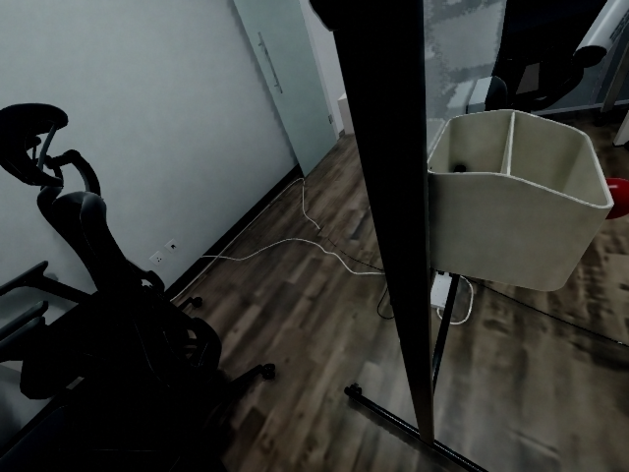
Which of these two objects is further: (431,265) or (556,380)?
(556,380)

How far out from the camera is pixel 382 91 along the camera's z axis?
11.2cm

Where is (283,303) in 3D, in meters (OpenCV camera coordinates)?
(-0.188, 0.409, 1.394)

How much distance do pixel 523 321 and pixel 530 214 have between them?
1098mm

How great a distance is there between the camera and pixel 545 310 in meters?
0.922

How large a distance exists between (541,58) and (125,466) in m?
2.366

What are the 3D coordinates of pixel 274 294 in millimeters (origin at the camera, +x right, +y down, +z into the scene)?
(-255, 375, 1472)

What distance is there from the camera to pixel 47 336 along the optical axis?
2.758 feet

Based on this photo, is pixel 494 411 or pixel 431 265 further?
pixel 494 411

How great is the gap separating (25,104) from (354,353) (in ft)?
4.053

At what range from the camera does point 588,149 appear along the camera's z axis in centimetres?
17.8

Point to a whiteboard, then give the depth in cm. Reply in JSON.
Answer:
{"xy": [450, 46], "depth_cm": 20.0}

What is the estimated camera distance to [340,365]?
1027 millimetres

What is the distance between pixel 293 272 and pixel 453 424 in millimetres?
1069

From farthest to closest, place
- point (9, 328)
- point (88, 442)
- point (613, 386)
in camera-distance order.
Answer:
point (9, 328), point (613, 386), point (88, 442)

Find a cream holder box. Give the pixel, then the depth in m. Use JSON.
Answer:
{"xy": [545, 175], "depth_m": 0.225}

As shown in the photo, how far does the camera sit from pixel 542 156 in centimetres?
21.7

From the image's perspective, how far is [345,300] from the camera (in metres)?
1.265

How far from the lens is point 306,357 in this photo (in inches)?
43.48
